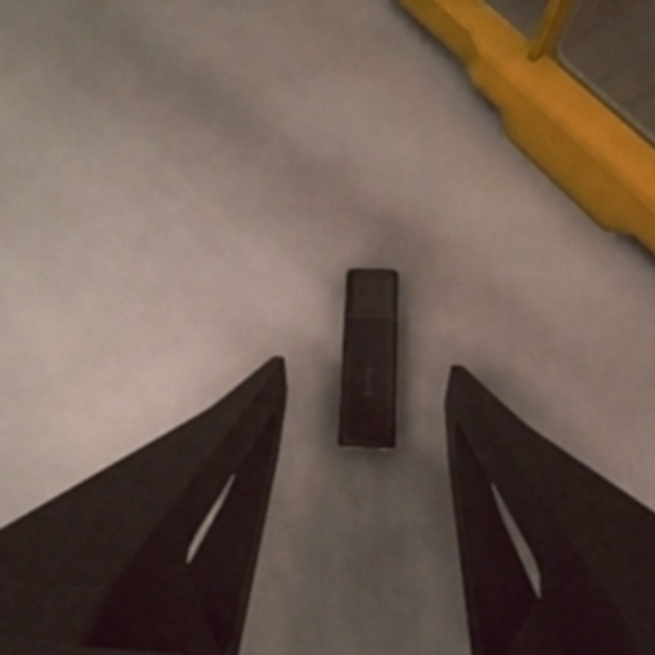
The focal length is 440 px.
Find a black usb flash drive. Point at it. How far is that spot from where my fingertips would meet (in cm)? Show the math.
Where the fingertips would meet: pixel (366, 378), depth: about 11.8 cm
Black usb flash drive: pixel (367, 382), depth: about 13.5 cm
Ahead = object depth - fingertip depth = 13.5 - 11.8 = 1.7 cm
Right of the fingertips: about 0.1 cm
Down from the fingertips: about 0.3 cm
Straight-line distance = sqrt(ahead^2 + right^2 + down^2) = sqrt(1.7^2 + 0.1^2 + 0.3^2) = 1.7 cm
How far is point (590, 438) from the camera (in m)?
0.14
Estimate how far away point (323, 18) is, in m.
0.19
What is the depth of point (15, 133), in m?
0.18
